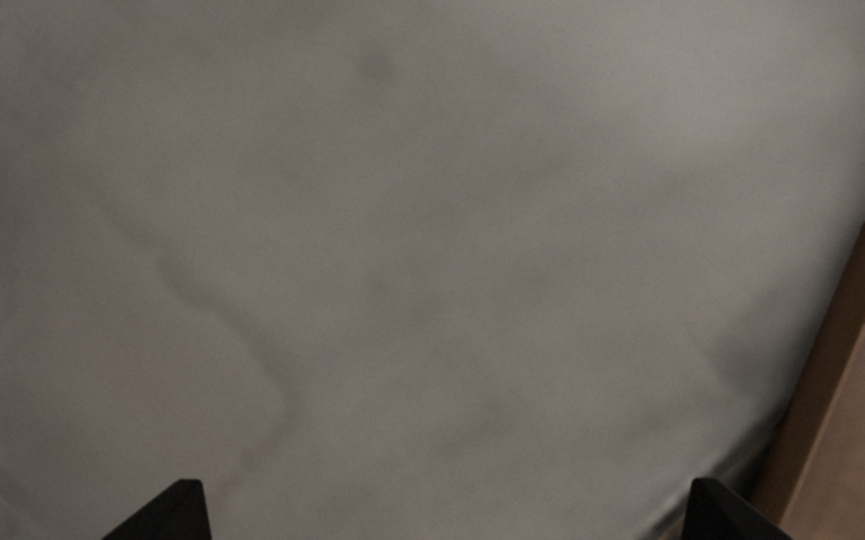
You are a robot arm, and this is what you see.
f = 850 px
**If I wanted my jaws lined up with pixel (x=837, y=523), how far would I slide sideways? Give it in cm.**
right 10.5 centimetres

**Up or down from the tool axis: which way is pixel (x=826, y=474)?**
down

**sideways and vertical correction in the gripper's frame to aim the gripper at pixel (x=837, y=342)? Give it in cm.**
right 10.2 centimetres and down 4.2 centimetres

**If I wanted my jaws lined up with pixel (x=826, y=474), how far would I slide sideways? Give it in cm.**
right 10.1 centimetres

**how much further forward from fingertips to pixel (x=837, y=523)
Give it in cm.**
8.7 centimetres

